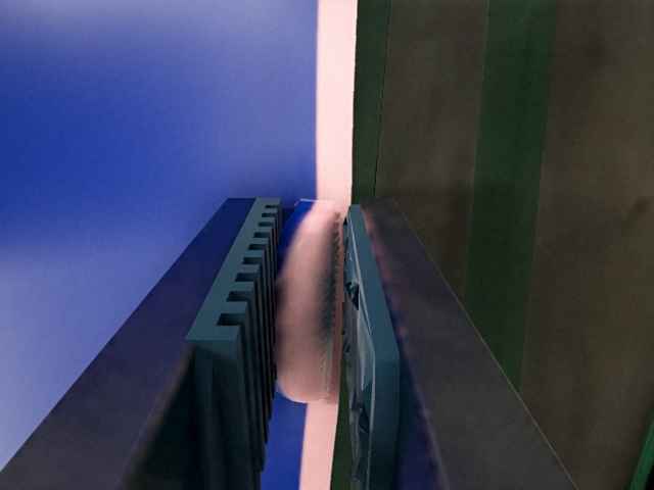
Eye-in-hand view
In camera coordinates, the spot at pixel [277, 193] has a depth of 0.075 m.
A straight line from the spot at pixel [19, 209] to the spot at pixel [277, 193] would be 0.062 m long.
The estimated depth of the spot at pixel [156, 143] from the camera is 0.081 m.
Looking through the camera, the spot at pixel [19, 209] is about 0.095 m away.
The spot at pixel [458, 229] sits 0.397 m from the camera.
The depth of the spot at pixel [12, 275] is 0.100 m.
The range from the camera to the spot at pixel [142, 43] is 0.078 m.
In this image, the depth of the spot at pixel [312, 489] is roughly 0.085 m.
